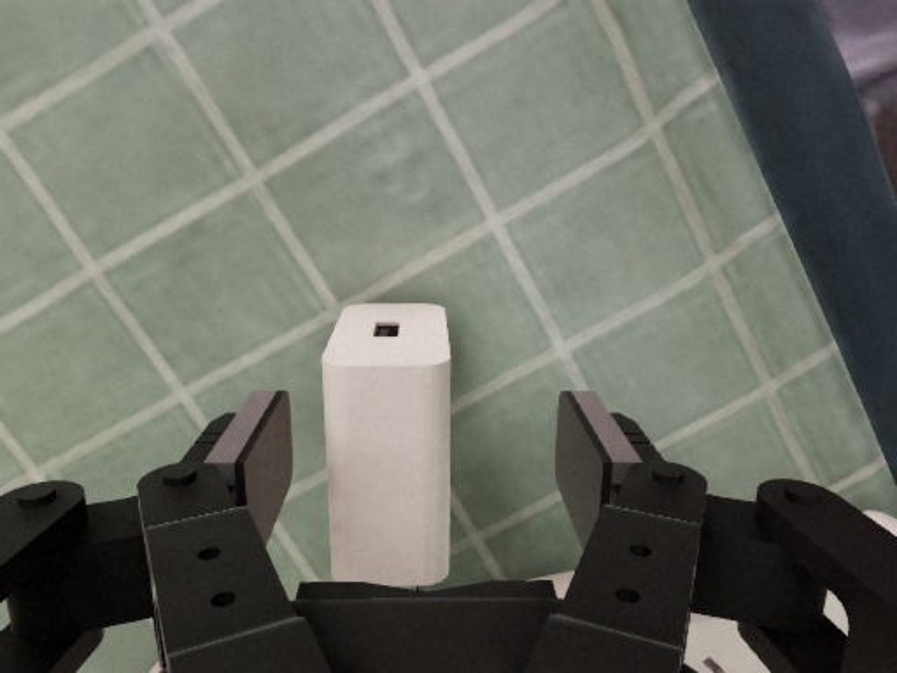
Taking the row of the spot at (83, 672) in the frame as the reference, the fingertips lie above it.
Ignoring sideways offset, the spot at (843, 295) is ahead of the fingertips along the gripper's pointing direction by 43 millimeters.
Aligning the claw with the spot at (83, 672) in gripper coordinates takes 104 millimeters left and 94 millimeters down.
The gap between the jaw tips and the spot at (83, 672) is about 146 millimeters.
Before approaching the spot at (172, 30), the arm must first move 58 millimeters left and 85 millimeters up.
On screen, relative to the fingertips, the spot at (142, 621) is lower.
